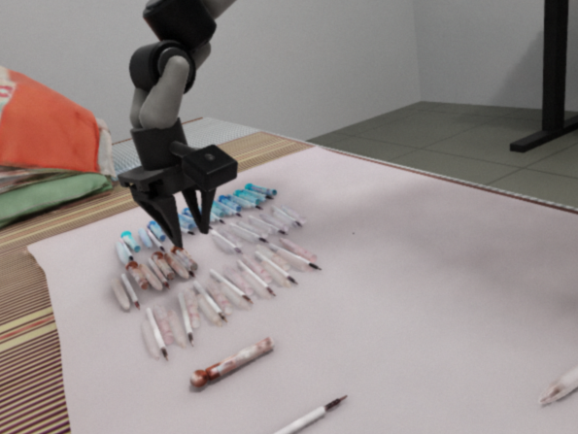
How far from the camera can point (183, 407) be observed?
0.39m

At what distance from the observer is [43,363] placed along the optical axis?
48.5cm

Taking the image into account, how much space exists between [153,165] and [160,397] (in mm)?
243

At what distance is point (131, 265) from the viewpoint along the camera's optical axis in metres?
0.64

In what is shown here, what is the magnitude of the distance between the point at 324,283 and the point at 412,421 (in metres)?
0.21

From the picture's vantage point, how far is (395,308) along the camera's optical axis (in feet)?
1.49

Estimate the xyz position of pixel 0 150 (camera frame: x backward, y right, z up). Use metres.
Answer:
(-0.962, -0.600, 0.137)

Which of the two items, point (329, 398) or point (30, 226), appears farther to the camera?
point (30, 226)

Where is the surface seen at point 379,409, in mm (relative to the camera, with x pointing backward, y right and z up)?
(-345, 67, -142)

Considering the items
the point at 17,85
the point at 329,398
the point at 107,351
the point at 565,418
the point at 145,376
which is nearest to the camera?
the point at 565,418

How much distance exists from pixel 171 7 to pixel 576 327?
0.48 metres

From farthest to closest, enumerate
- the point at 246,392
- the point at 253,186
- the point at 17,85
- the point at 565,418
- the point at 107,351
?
the point at 17,85 > the point at 253,186 > the point at 107,351 > the point at 246,392 > the point at 565,418

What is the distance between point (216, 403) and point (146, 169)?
0.878 ft

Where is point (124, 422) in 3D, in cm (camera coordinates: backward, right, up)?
(-38.3, -13.6, -17.1)

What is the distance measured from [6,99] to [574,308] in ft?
3.63

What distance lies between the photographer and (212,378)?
405 mm

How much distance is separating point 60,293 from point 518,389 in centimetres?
55.5

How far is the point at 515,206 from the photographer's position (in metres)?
0.60

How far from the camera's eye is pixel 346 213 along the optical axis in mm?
686

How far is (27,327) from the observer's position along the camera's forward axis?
0.56m

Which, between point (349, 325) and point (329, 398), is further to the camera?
point (349, 325)

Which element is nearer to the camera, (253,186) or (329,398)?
(329,398)

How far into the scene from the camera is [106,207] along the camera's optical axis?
0.95 m
